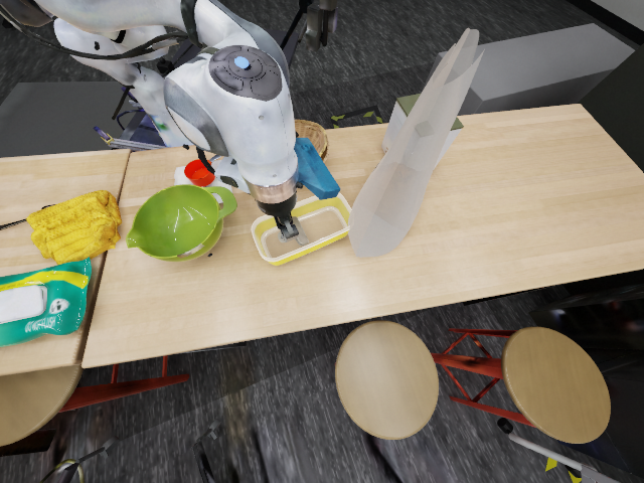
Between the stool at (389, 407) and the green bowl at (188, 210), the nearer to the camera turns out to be the green bowl.
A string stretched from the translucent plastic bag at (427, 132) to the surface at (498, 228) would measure 21.1 inches.
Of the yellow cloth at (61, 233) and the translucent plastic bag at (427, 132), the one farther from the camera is the yellow cloth.
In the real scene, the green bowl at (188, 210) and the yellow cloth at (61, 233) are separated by 11.3 inches, point to point.
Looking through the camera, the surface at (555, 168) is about 27.4 inches away.
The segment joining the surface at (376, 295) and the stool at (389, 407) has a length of 17.0 inches.
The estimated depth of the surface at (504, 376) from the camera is 30.0 inches.
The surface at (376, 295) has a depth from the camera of 20.9 inches.
